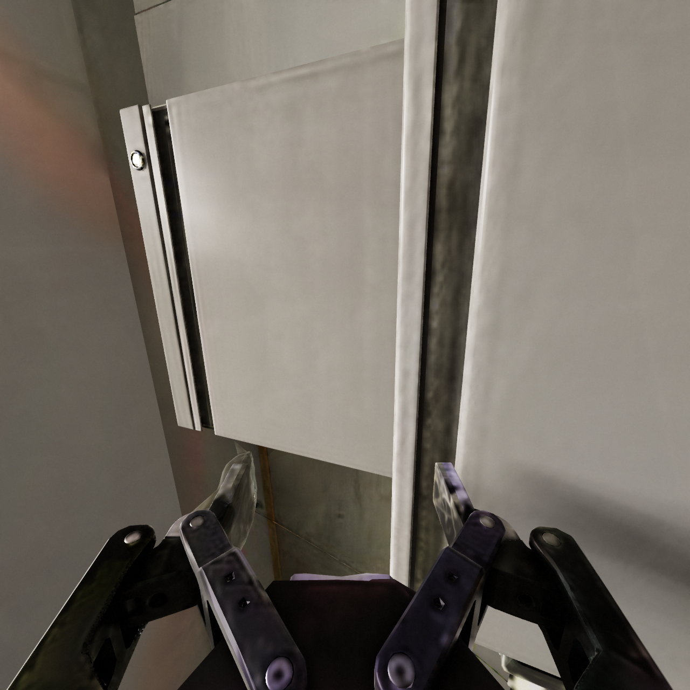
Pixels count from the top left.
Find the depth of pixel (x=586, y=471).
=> 5.7in
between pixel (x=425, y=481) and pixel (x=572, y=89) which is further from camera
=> pixel (x=425, y=481)
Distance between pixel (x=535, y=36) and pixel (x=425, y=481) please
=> 8.2in
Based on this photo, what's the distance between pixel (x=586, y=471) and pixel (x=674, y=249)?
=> 3.8in
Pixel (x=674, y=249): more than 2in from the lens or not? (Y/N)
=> Y
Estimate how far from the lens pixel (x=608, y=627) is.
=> 3.1in
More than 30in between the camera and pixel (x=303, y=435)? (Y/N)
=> N
